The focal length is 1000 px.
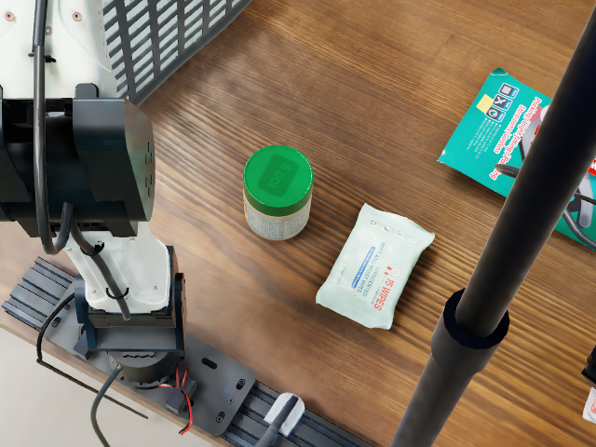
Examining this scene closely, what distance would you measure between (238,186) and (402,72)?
0.23m

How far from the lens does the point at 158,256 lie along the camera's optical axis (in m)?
0.77

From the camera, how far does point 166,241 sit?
100.1 cm

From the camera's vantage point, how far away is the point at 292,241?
1.00m

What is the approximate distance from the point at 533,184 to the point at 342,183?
0.71 metres

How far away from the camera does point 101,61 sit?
512 mm

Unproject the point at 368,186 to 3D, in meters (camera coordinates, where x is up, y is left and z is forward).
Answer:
(0.038, -0.073, 1.033)

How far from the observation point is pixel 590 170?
1.02 m

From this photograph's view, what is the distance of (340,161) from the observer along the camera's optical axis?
104.4 centimetres

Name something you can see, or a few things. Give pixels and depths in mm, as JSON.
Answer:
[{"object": "wet wipes pack", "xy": [376, 275], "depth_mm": 965}, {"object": "jar", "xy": [283, 231], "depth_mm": 978}]

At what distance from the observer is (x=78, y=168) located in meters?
0.56

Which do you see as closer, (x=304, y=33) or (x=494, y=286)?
(x=494, y=286)

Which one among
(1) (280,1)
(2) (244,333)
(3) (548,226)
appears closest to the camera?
(3) (548,226)

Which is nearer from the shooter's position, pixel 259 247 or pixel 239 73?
pixel 259 247

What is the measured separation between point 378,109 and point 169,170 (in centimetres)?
23.3

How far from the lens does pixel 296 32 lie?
1110 millimetres

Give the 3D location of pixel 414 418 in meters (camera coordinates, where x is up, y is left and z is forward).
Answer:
(-0.115, -0.069, 0.589)

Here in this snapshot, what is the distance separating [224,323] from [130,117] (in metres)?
0.47
